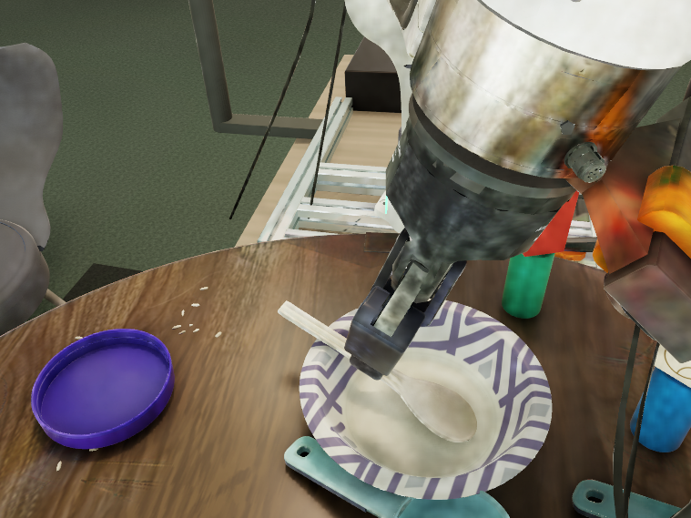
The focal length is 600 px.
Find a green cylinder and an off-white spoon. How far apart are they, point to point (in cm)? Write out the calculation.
Green cylinder: pixel (522, 286), depth ≈ 43.4 cm
Off-white spoon: pixel (440, 408), depth ≈ 38.7 cm
Offset in the image plane ≈ 10.2 cm
Depth offset = 43.4 - 38.7 = 4.7 cm
Total distance = √(offset in the image plane² + depth offset²) = √(10.2² + 4.7²) = 11.2 cm
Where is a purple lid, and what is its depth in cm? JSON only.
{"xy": [66, 397], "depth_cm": 41.8}
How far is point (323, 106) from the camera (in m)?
1.33
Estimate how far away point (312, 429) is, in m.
0.35
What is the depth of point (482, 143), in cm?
21.1
